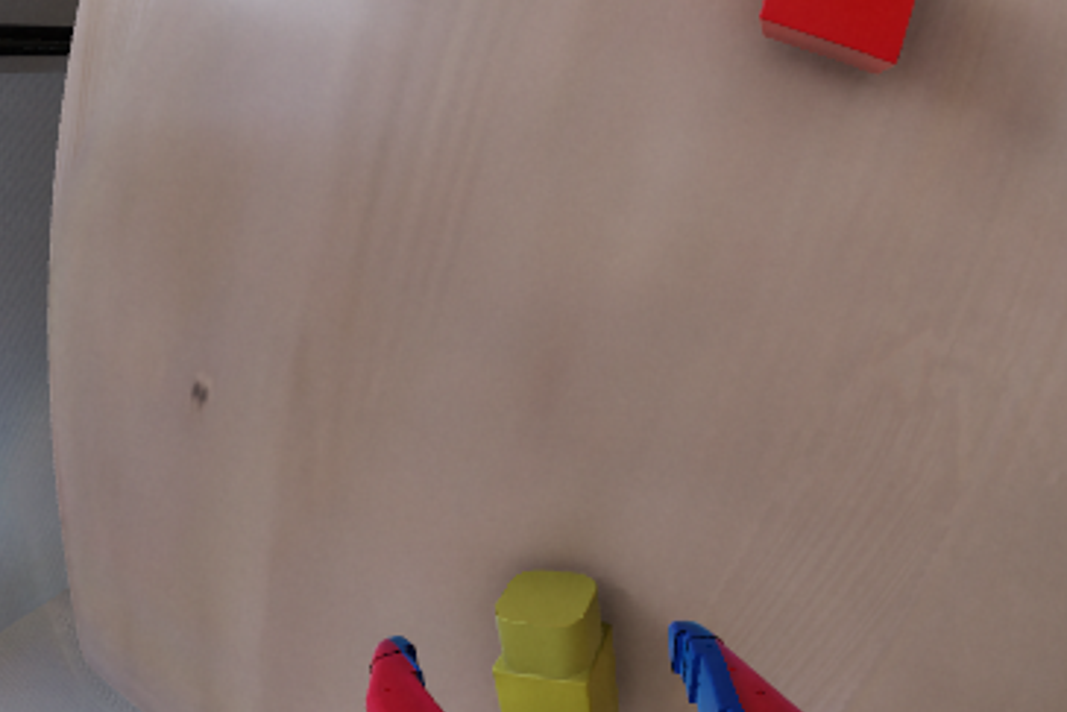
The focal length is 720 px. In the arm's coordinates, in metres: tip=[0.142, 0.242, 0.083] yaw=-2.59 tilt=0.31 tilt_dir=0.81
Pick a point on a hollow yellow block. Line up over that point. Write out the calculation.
Hollow yellow block: pixel (578, 698)
Spot straight below the gripper: (654, 522)
Error right in the image ~ -0.014 m
Error up in the image ~ -0.048 m
Image right, in the arm's axes = (cos(yaw), sin(yaw)) = (cos(-2.59), sin(-2.59)) = (-0.852, -0.524)
Image up, in the arm's axes = (-sin(yaw), cos(yaw)) = (0.524, -0.852)
Move = error right * image right + error up * image up = -0.014 * (-0.852, -0.524) + (-0.048) * (0.524, -0.852) = (-0.013, 0.048) m
New position = tip + move = (0.142, 0.242) + (-0.013, 0.048) = (0.129, 0.290) m
Distance to move = sqrt((-0.013)**2 + 0.048**2) = 0.050 m
Lined up before moving (within 0.02 m)? 0.050 >= 0.02, so no
